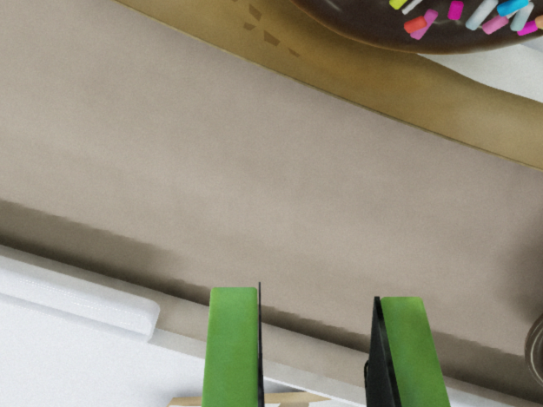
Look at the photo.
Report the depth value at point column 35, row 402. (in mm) 322 millimeters
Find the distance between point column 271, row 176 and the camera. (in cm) 20.8 centimeters
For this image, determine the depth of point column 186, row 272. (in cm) 24.6 centimeters
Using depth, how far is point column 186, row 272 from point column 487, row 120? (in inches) 5.3 inches
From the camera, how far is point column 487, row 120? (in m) 0.151 meters
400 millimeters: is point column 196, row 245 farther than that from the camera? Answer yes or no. no
